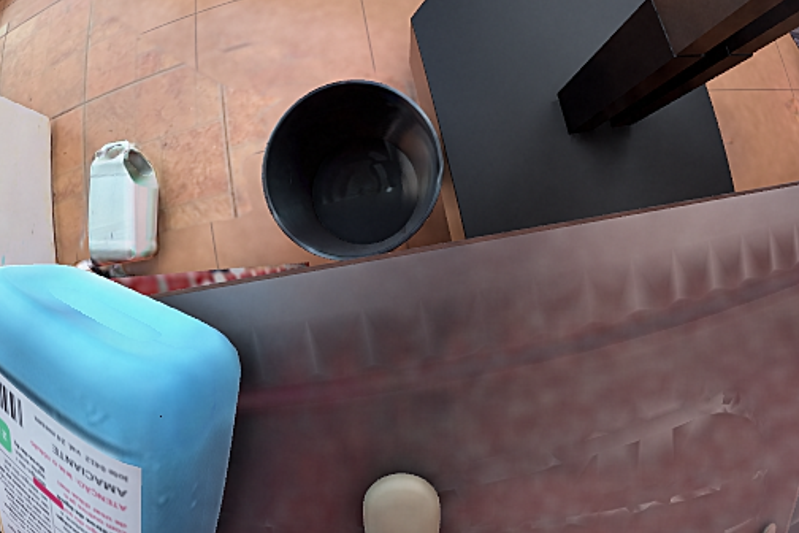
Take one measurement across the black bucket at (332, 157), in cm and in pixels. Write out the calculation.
Physical span ~ 31.5 cm
Opposite edges: (261, 184), (442, 153)
Span in the image = sqrt((442 - 261)**2 + (184 - 153)**2) = 184 px
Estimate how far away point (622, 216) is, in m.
0.148
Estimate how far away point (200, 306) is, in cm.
14.7
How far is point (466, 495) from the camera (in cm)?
15.4
